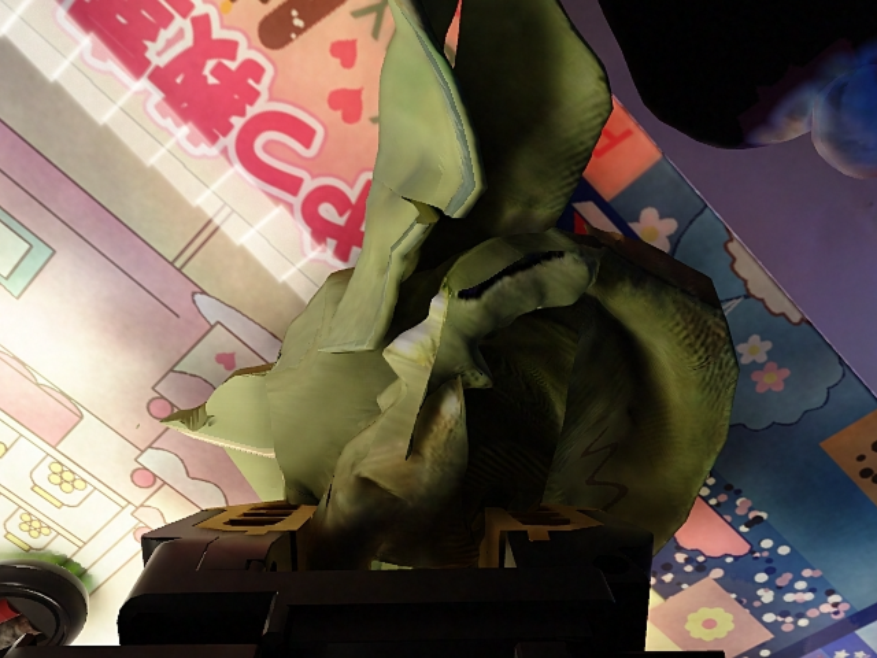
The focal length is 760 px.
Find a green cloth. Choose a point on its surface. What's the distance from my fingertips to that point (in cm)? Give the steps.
Where the fingertips would meet: at (404, 526), depth ≈ 19.6 cm
Green cloth: at (415, 422), depth ≈ 14.5 cm
Forward = object depth - fingertip depth = 14.5 - 19.6 = -5.1 cm
Right of the fingertips ≈ 0.3 cm
Down from the fingertips ≈ -3.3 cm
Distance = √(forward² + right² + down²) = √((-5.1)² + 0.3² + (-3.3)²) = 6.1 cm
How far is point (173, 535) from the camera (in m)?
0.130
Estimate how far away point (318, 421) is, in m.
0.170
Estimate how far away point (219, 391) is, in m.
0.191
